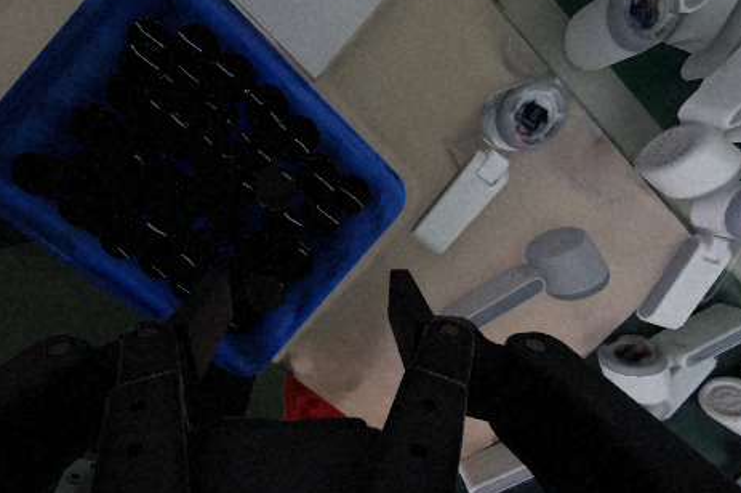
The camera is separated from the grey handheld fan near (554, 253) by 304 millimeters.
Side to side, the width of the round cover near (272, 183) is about 37 millimeters.
